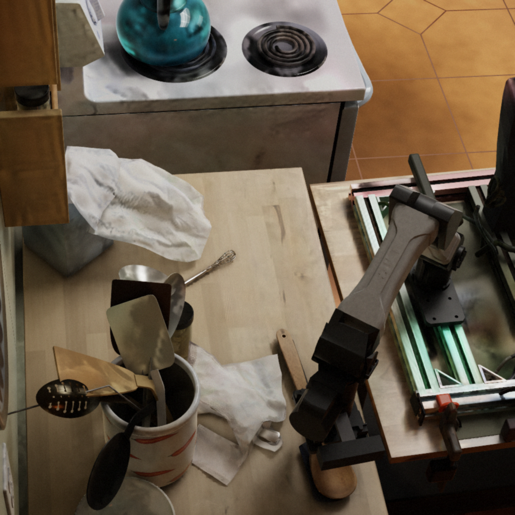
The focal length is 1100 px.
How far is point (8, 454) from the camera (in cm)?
148.2
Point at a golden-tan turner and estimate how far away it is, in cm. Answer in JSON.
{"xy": [72, 360], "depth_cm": 152.2}
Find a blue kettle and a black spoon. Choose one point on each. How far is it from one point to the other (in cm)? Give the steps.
Blue kettle: at (141, 31), depth ≈ 219.3 cm
Black spoon: at (101, 475), depth ≈ 146.2 cm
Offset in the image plane ≈ 73.8 cm
Depth offset = 219.3 - 146.2 = 73.1 cm
Straight-line distance = √(offset in the image plane² + depth offset²) = √(73.8² + 73.1²) = 103.9 cm
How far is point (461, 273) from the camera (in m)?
2.029
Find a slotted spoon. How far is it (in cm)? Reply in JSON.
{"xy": [42, 400], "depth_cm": 145.8}
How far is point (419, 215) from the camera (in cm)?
151.4
